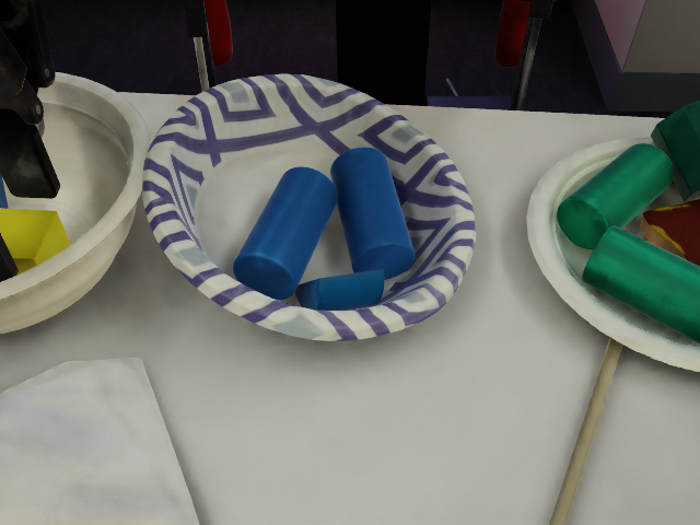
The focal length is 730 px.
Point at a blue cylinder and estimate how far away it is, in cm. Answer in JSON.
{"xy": [284, 216], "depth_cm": 31.6}
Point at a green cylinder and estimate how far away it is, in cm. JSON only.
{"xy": [634, 269], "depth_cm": 31.3}
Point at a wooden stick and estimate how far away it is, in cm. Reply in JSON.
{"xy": [613, 359], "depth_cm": 31.2}
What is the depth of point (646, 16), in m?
1.50
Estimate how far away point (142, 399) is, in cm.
30.1
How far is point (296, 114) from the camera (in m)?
0.37
